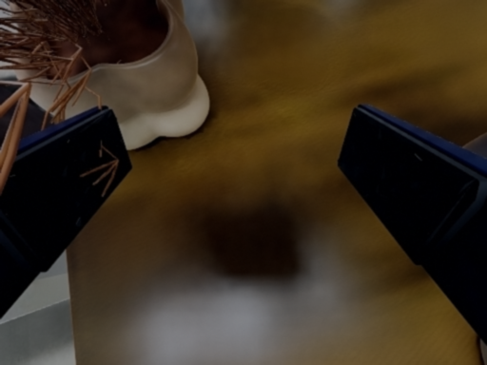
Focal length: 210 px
Tell me which way, left or right, the TCP should go for point (284, 202).
For point (284, 202), it's right.

Sideways adjustment for point (331, 248)?
About 7.1 centimeters to the right.

How far away along the pointing direction is point (331, 248) from the gripper fingertips?
About 2.2 centimeters along the axis.

Exercise: find the lateral displacement from the fingertips to point (133, 127).
Looks like 7.2 centimeters to the left.

Point (133, 127) — how far ahead of the fingertips along the approach axis?
Estimated 6.3 centimeters.

